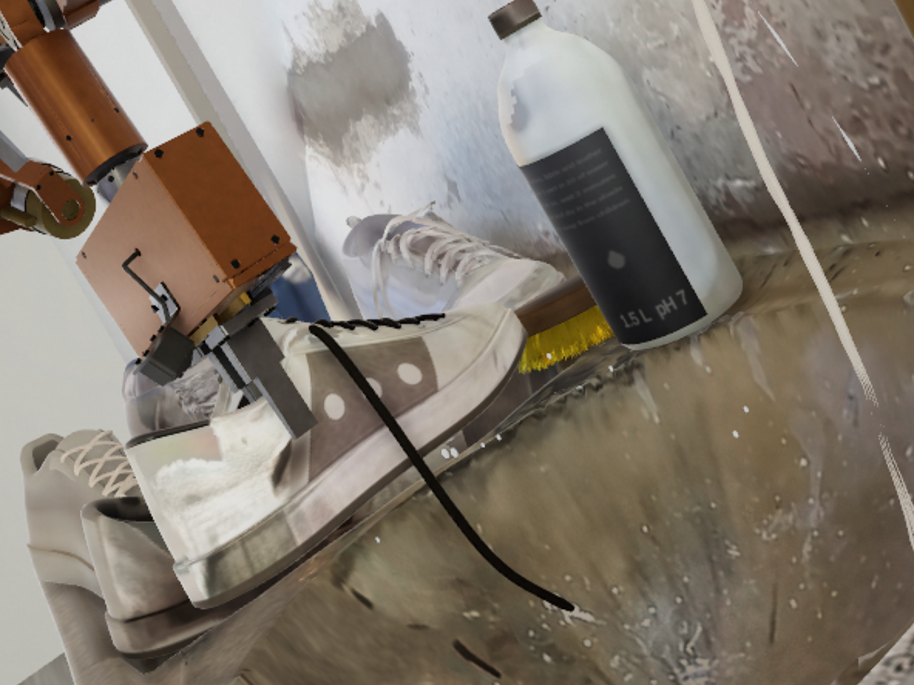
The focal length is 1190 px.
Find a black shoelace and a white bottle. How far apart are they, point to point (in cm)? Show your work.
Black shoelace: at (338, 357), depth ≈ 67.9 cm
White bottle: at (575, 138), depth ≈ 76.0 cm
Gap in the image plane ≈ 19.6 cm
Depth gap = 76.0 - 67.9 = 8.1 cm
Total distance = sqrt(gap in the image plane^2 + depth gap^2) = sqrt(19.6^2 + 8.1^2) = 21.2 cm
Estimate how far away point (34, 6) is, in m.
0.675
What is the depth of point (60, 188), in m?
1.117
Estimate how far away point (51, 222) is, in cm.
112.2
